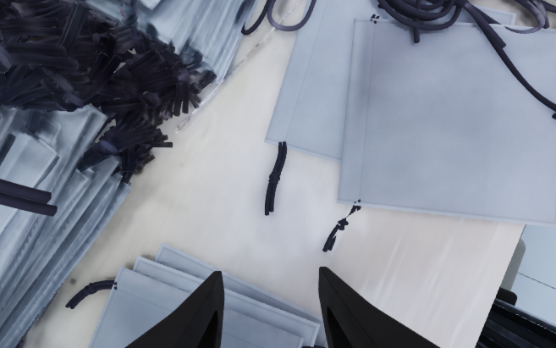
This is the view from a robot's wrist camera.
What's the z-distance of the grey pouch at x=403, y=135 from the camera? Measure in mm. Leave out the unit.
Answer: 222
What's the z-distance of the spot at x=457, y=41 from the camera? Measure in mm. Leave out the unit.
Answer: 230
What's the z-distance of the spot at x=403, y=201 from the camera? Measure in mm. Leave out the unit.
Answer: 217
What's the z-distance of the spot at x=322, y=91 from the camera? Measure in mm. Leave out the unit.
Answer: 230
